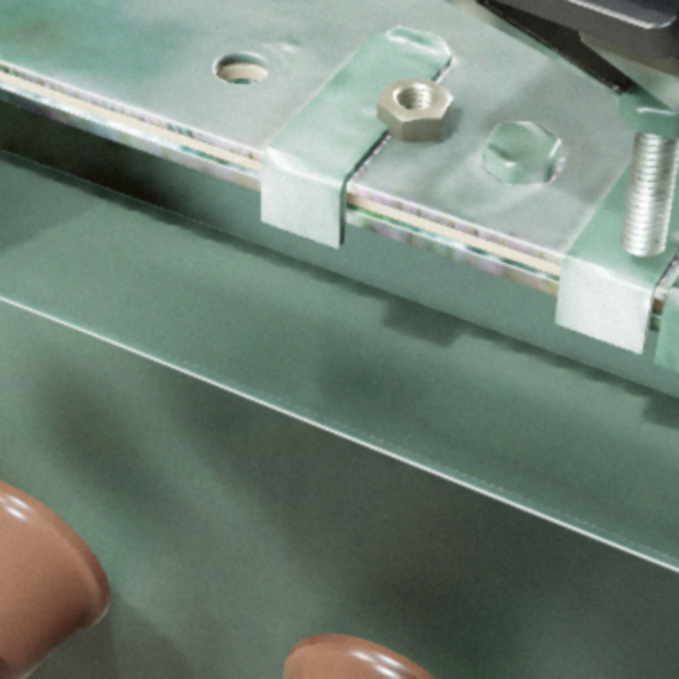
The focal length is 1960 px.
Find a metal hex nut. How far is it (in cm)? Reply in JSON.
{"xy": [419, 92], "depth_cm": 43.7}
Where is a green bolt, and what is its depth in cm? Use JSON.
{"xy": [631, 104], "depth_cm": 37.3}
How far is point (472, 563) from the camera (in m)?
0.44
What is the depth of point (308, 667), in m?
0.48
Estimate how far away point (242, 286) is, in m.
0.52
